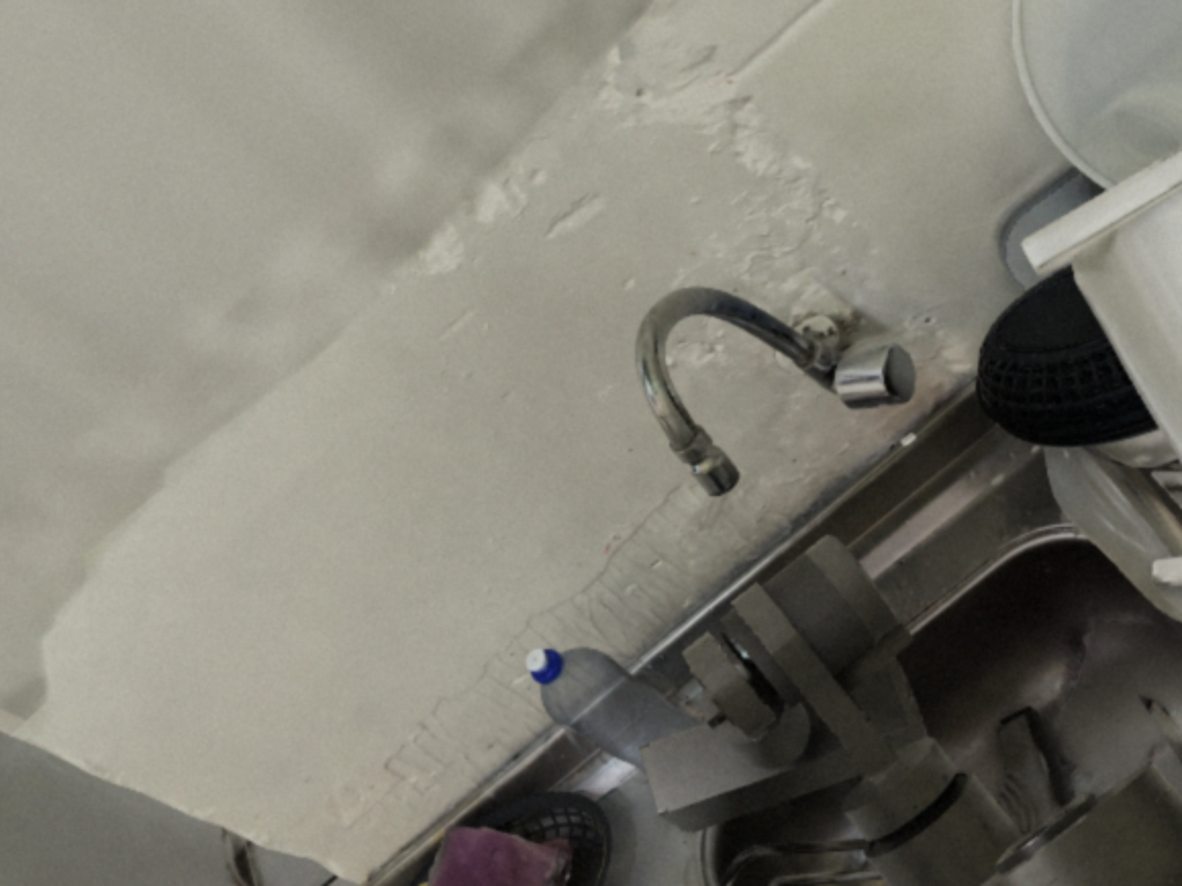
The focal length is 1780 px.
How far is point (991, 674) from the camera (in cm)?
141.8
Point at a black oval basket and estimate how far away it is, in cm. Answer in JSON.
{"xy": [582, 878], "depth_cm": 142.1}
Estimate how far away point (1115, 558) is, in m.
1.17
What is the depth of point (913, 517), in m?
1.40
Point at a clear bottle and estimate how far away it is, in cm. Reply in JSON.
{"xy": [627, 713], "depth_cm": 129.0}
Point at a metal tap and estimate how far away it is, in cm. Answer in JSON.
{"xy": [809, 335], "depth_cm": 127.2}
